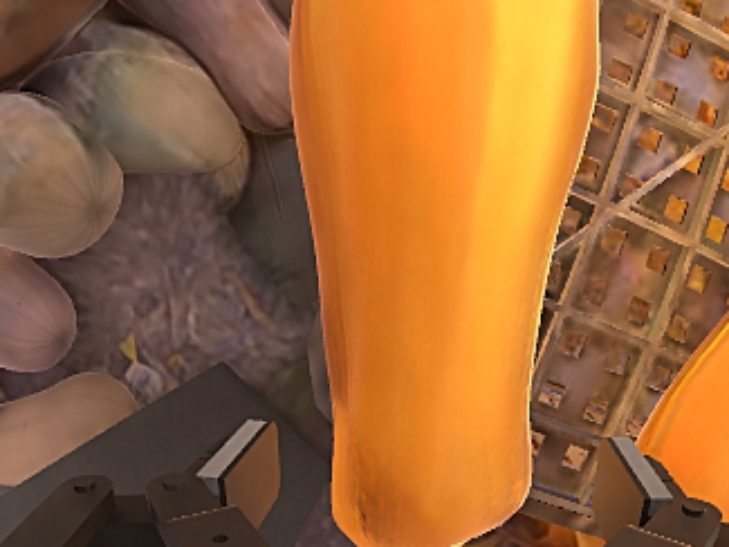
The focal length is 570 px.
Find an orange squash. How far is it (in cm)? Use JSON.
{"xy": [400, 108], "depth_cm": 13.8}
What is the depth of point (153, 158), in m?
0.41
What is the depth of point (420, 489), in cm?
16.1
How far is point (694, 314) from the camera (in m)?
0.21
